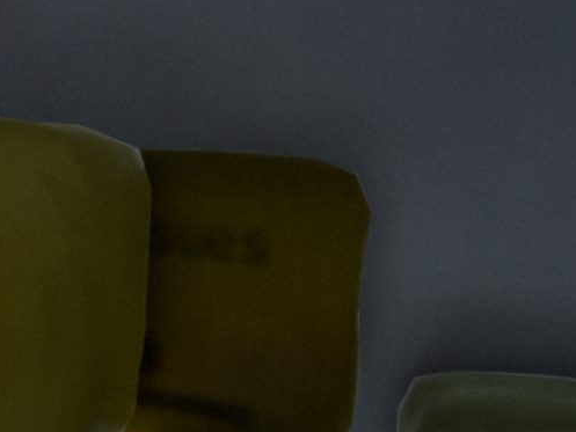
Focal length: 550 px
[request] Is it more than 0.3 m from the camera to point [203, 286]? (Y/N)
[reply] N
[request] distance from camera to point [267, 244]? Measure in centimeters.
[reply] 18
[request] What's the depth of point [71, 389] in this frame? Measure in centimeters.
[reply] 13
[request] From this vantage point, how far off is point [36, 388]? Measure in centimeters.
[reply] 13
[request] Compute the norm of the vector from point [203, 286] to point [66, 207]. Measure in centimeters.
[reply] 6
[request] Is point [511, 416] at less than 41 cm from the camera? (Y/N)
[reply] Y
